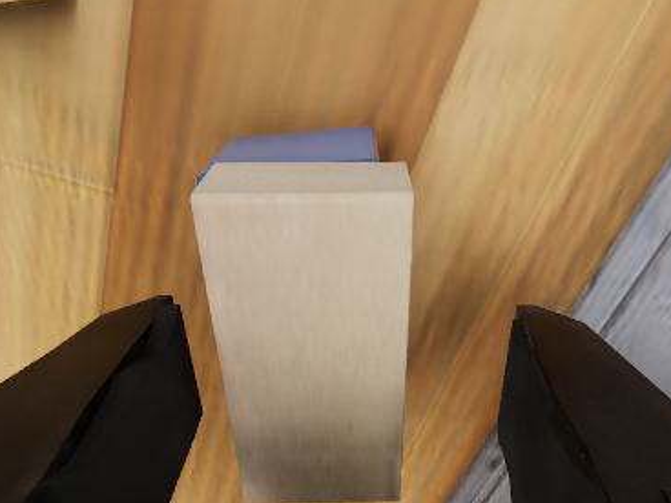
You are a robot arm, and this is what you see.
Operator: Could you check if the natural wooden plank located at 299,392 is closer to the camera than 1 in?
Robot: no
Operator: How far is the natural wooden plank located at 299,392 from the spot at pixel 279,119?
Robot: 2.2 in
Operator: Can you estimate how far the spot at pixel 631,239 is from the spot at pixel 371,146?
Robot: 2.5 in
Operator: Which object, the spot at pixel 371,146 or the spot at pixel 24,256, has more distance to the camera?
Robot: the spot at pixel 24,256
